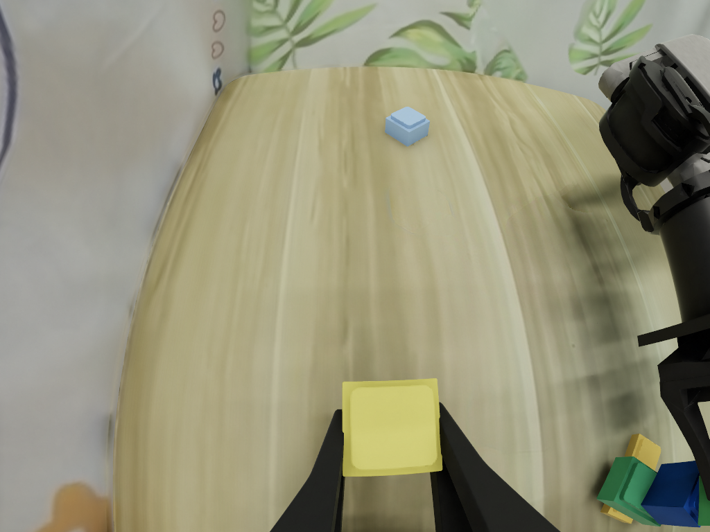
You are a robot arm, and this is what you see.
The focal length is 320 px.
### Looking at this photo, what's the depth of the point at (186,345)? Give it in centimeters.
20.4

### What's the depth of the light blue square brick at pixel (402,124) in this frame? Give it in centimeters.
28.6

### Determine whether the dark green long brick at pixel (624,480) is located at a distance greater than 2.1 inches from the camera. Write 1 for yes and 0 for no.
1

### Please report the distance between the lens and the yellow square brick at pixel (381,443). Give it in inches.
3.4

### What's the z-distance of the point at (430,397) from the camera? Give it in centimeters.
9.3

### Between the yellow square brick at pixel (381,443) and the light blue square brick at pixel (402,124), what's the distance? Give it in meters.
0.278

